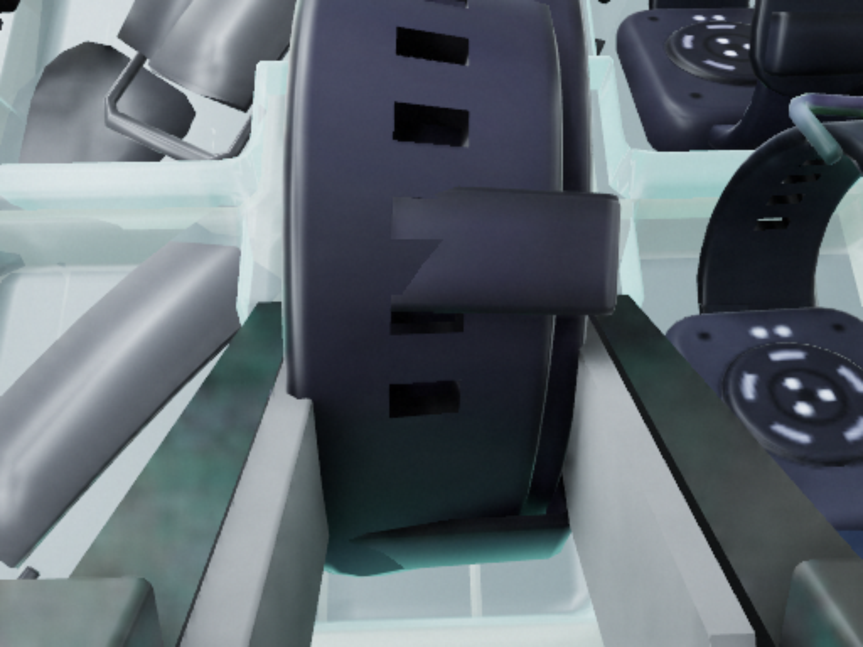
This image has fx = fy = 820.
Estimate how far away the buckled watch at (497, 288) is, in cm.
5.6
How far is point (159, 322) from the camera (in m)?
0.133
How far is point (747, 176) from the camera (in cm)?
12.5
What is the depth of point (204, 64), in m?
0.148
